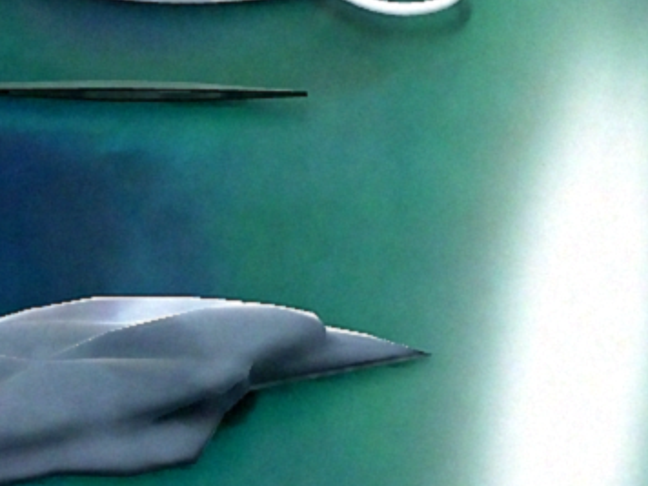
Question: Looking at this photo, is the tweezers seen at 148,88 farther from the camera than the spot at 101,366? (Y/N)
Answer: Y

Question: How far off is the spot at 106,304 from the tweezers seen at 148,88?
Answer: 13.1 cm

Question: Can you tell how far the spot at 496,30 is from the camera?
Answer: 73.6 cm

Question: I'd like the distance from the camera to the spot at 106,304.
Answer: 58.0 cm

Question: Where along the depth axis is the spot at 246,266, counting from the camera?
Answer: 61.1 cm

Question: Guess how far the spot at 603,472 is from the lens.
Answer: 52.4 cm

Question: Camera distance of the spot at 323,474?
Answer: 52.7 cm

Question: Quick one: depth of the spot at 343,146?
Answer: 67.0 cm

